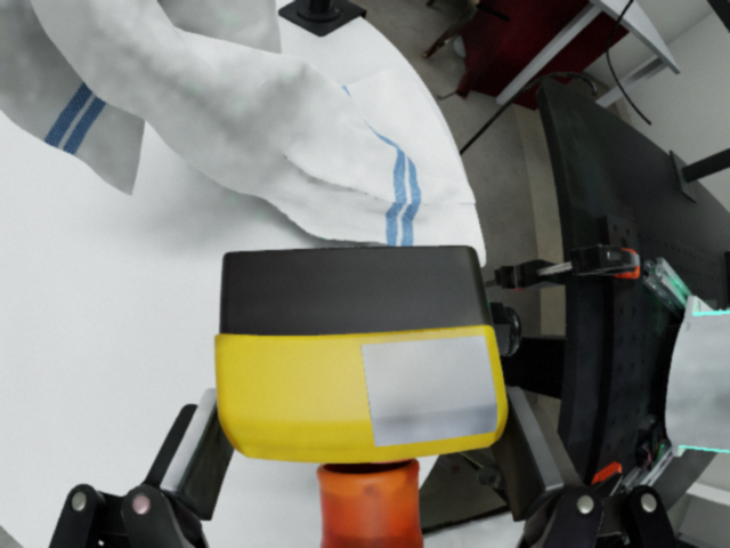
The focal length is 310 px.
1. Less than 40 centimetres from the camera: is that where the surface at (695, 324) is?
Yep.
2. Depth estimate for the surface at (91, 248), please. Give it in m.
I'd say 0.212 metres.
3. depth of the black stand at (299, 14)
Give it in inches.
It's about 10.7 inches away.
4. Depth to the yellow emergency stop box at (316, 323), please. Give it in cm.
The camera is 8.0 centimetres from the yellow emergency stop box at (316, 323).
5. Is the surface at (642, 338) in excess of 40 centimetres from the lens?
Nope.
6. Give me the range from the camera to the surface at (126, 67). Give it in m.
About 0.068 metres.
